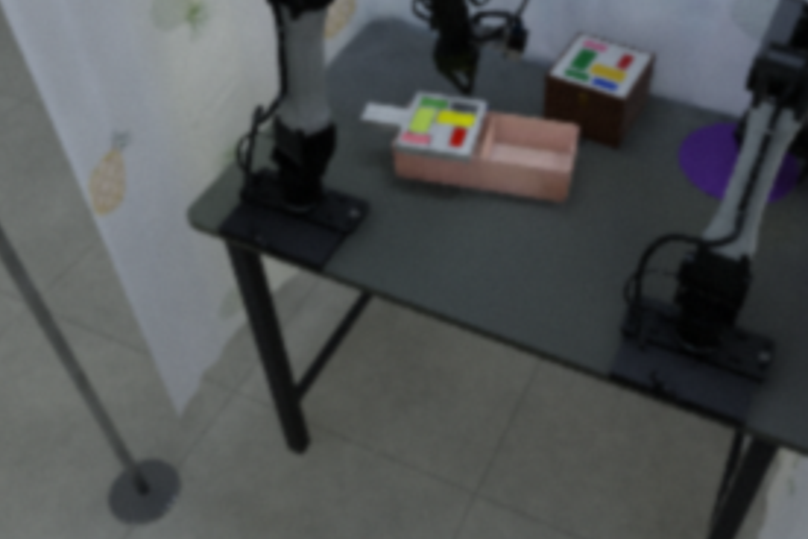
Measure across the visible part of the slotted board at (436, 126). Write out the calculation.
Actual size ≈ 18.9 cm
Edges: (363, 115), (480, 133)
Size in pixels = √((480 - 363)² + (133 - 115)²) = 118 px
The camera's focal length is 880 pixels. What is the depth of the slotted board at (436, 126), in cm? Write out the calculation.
Distance = focal length × actual size / size in pixels = 880 × 18.9 / 118 = 140.9 cm
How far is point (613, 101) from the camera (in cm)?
140.5
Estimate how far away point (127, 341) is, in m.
2.074
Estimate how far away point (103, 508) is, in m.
1.785
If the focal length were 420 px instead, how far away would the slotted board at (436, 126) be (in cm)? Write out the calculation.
Distance = focal length × actual size / size in pixels = 420 × 18.9 / 118 = 67.3 cm
